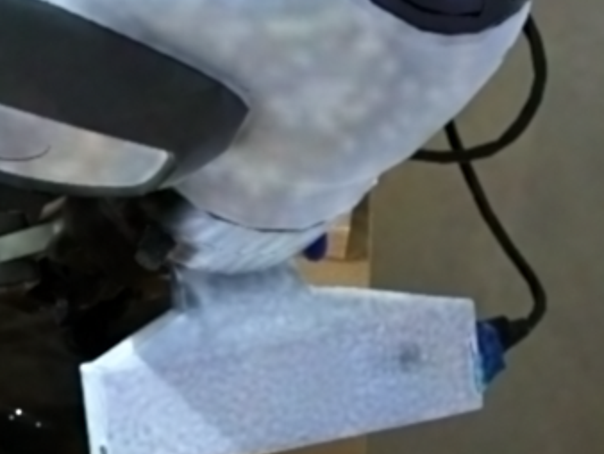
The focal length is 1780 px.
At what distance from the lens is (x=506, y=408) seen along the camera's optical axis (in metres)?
1.26

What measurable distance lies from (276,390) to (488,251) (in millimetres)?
645

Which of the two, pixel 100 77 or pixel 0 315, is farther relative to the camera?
pixel 0 315

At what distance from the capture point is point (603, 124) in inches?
45.40

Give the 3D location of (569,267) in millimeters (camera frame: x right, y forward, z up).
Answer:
(179, 1205, -27)

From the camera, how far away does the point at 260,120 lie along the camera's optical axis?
469 millimetres

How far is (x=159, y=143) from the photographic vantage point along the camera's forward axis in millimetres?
453

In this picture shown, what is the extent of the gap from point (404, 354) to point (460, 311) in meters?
0.03

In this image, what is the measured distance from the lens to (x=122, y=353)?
0.56 m

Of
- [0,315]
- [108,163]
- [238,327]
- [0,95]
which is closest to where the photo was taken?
[0,95]

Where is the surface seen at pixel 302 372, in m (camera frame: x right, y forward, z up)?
(0.000, 0.577, -0.047)

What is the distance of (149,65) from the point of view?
440 millimetres

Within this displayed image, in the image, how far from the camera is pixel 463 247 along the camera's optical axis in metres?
1.20

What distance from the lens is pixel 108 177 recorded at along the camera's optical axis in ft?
1.57

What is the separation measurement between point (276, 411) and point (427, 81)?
0.540ft

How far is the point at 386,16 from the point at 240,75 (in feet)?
0.15

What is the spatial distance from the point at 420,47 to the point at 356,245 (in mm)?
473

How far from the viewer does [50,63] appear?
0.43 meters

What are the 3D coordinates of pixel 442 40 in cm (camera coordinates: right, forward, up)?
(3.4, 43.1, 4.5)

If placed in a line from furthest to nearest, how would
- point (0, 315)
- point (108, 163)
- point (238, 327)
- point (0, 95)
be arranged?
point (0, 315) > point (238, 327) > point (108, 163) > point (0, 95)

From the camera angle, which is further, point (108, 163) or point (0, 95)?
point (108, 163)

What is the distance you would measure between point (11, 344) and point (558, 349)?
0.58m
